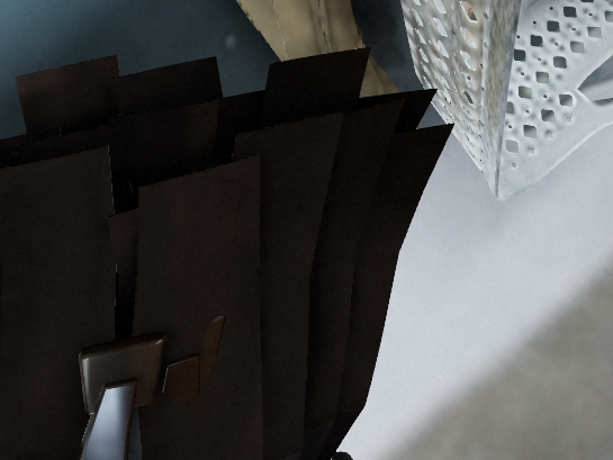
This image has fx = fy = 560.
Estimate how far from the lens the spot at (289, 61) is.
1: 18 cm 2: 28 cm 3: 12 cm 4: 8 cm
4
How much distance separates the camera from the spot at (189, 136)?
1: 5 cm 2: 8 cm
2
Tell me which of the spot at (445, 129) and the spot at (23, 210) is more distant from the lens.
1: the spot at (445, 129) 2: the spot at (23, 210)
1
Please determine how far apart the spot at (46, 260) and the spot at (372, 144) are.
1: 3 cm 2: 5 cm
2
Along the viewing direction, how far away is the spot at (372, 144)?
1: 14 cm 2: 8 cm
2
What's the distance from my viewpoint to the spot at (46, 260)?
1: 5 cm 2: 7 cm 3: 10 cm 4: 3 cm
2
